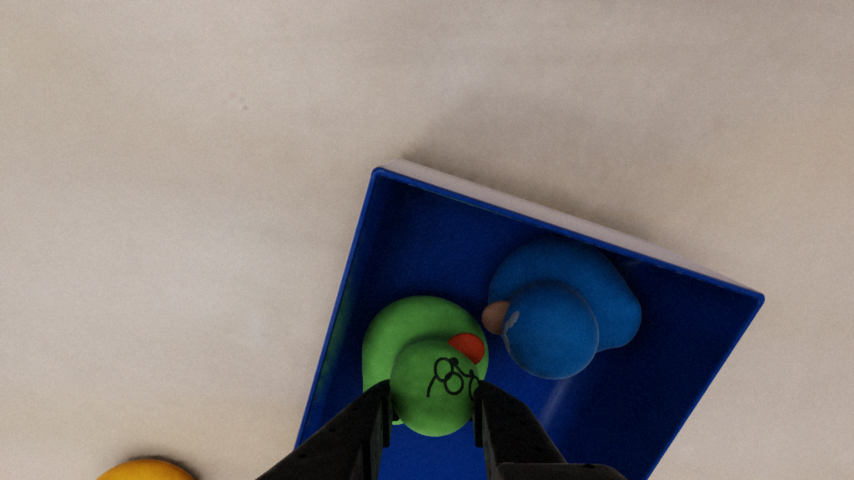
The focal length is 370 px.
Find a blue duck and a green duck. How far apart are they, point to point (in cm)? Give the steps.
Blue duck: pixel (569, 307), depth ≈ 9.9 cm
Green duck: pixel (446, 342), depth ≈ 10.9 cm
Gap in the image plane ≈ 3.5 cm
Depth gap = 10.9 - 9.9 = 1.0 cm
Straight-line distance = √(gap in the image plane² + depth gap²) = √(3.5² + 1.0²) = 3.6 cm
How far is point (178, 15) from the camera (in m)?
0.115
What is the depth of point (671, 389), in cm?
10.6
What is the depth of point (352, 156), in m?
0.127
